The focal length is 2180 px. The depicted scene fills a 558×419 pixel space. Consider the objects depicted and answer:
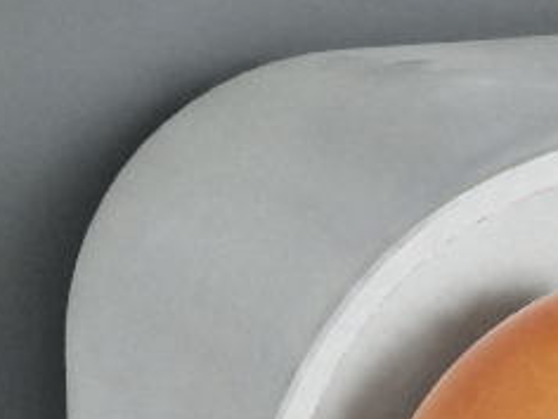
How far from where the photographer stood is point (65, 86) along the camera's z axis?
0.919 feet

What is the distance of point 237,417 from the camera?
0.209 meters

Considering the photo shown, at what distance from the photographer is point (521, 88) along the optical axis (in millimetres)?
231

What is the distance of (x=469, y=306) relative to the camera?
30.8cm

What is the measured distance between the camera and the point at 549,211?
309mm

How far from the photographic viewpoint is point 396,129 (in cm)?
22.5

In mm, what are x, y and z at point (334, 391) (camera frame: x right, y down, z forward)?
(8, 25, 304)

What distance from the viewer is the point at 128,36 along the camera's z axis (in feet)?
0.925

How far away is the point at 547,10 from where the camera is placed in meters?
0.304

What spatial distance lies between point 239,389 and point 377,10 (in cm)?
9.6

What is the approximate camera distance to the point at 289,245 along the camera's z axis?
0.216 metres

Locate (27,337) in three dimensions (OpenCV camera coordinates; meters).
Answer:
(-0.033, 0.017, 0.287)

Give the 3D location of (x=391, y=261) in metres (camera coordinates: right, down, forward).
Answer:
(0.010, 0.005, 0.197)
